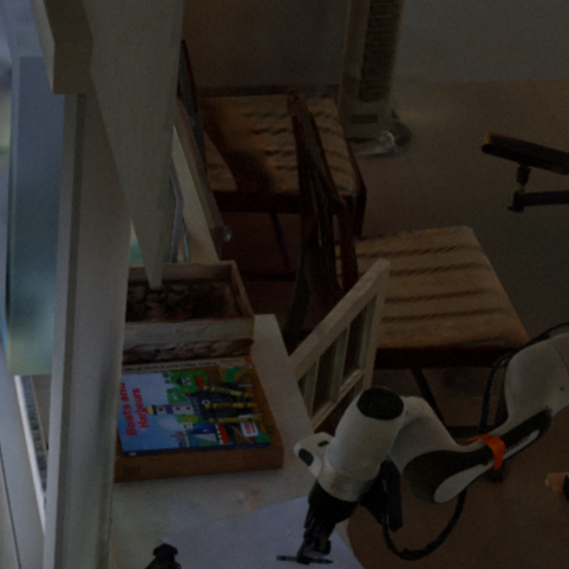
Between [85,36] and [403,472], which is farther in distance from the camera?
[403,472]

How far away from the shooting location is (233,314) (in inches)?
156.99

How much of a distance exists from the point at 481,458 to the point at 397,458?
12.8cm

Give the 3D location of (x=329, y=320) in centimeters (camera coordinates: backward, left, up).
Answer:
(-428.7, -9.0, -7.1)

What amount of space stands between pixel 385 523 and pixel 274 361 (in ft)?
2.327

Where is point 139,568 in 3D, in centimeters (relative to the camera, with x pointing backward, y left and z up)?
(-352.0, 23.4, -46.0)

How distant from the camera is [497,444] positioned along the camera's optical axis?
331.1 cm

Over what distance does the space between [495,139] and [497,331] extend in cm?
123.3

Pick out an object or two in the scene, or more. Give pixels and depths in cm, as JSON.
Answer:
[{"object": "blue book", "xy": [176, 399], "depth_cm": 377.4}]

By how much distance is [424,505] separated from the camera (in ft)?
17.560

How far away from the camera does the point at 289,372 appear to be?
396.6 centimetres

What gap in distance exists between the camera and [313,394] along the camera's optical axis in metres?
4.322

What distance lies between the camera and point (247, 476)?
3726mm

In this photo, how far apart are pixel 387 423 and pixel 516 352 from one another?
12.87 inches

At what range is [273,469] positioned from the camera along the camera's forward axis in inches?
147.48

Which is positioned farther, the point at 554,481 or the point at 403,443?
the point at 554,481

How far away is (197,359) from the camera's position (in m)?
3.887

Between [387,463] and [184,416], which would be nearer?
[387,463]
